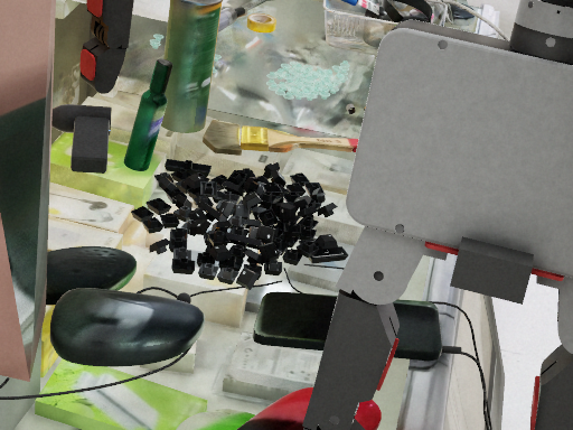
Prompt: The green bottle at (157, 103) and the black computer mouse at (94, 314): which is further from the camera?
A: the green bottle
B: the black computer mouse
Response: A: the green bottle

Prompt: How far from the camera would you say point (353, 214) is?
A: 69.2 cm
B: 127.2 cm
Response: A: 69.2 cm

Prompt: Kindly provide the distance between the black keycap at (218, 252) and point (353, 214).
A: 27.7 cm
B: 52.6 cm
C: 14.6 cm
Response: B: 52.6 cm

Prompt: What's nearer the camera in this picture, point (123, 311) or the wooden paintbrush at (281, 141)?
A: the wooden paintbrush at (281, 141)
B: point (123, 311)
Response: B: point (123, 311)

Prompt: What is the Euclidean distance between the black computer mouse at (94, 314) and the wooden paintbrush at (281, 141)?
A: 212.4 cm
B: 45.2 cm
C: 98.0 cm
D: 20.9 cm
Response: B: 45.2 cm

